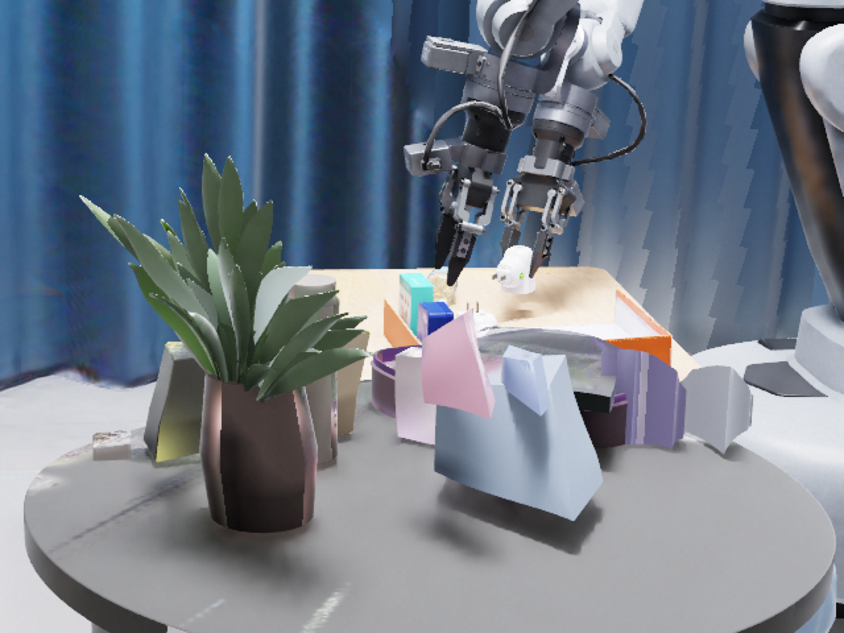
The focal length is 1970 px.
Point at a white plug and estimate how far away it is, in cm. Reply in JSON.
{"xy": [505, 272], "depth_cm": 250.5}
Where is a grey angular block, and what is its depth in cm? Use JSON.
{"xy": [714, 391], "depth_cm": 189.8}
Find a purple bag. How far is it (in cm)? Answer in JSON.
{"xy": [656, 387], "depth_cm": 189.1}
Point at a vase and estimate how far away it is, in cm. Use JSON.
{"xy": [273, 470], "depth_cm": 163.1}
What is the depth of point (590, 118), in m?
2.558
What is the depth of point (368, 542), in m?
1.650
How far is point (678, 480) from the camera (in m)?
1.820
